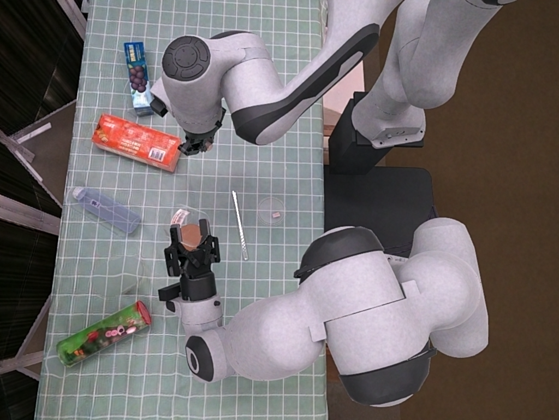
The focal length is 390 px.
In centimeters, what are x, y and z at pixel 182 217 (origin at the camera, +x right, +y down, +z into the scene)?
(-20.0, 1.6, 80.6)

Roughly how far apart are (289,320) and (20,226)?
98.8cm

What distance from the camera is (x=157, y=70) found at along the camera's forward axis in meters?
1.152

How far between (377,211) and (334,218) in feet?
0.628

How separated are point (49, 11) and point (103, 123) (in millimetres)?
497

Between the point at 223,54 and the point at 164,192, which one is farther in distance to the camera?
the point at 164,192

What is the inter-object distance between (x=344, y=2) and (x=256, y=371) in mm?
488

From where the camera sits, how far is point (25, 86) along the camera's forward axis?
1406 mm

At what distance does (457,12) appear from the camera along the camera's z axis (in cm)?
67.2

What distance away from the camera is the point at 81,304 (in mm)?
994

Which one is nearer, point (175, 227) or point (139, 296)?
point (175, 227)

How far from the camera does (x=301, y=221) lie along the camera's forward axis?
1.091 metres

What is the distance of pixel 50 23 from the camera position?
1.256 meters

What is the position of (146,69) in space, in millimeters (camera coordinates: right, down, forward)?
(-376, -395, 1100)

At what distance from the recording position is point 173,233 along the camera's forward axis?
2.612 ft

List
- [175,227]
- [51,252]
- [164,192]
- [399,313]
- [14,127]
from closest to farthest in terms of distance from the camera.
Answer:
[399,313] → [175,227] → [164,192] → [51,252] → [14,127]

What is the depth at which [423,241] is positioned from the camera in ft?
2.397
